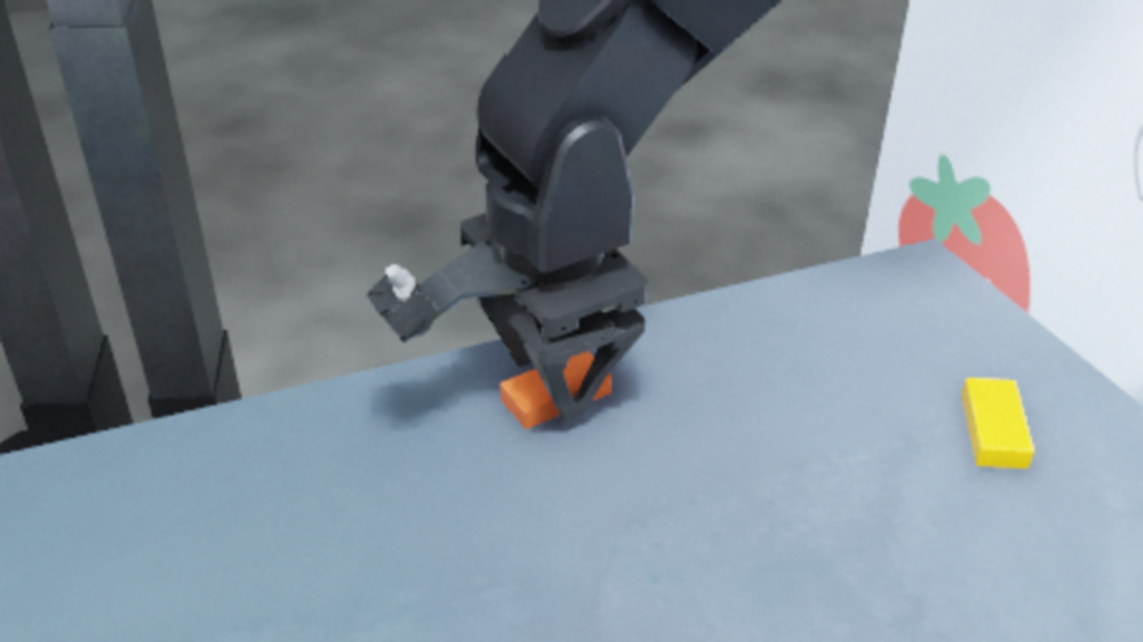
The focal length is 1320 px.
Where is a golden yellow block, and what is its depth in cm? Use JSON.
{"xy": [993, 421], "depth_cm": 76.6}
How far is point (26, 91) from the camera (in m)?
0.890
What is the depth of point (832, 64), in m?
2.607
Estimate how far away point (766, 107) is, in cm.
248.3
